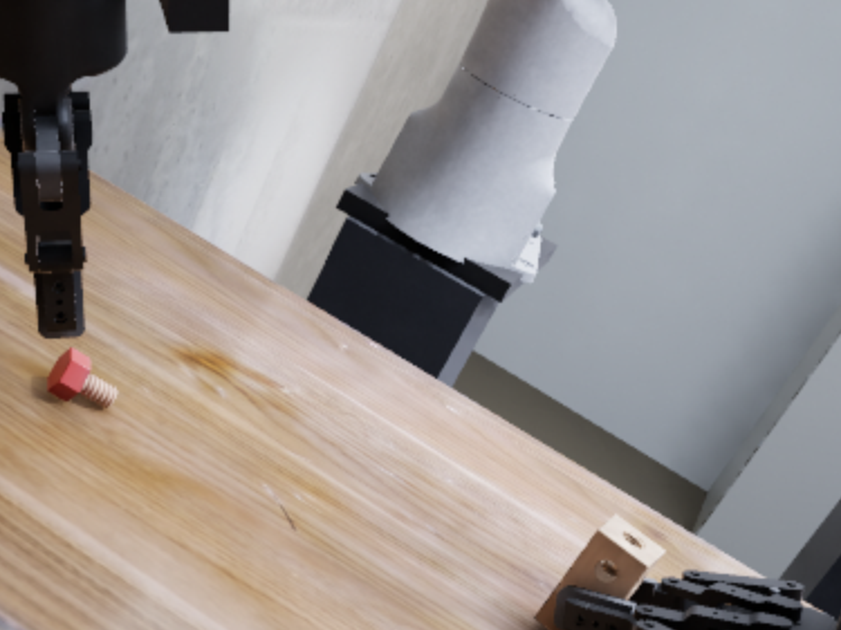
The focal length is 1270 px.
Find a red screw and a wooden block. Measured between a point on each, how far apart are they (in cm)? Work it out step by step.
Red screw: at (77, 364), depth ≈ 64.5 cm
Wooden block: at (608, 561), depth ≈ 64.2 cm
Offset across the image ≈ 28.7 cm
Depth offset = 64.5 - 64.2 = 0.3 cm
Straight-line distance = √(offset across the image² + depth offset²) = √(28.7² + 0.3²) = 28.7 cm
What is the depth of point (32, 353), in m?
0.69
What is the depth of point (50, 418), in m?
0.64
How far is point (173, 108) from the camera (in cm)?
168.0
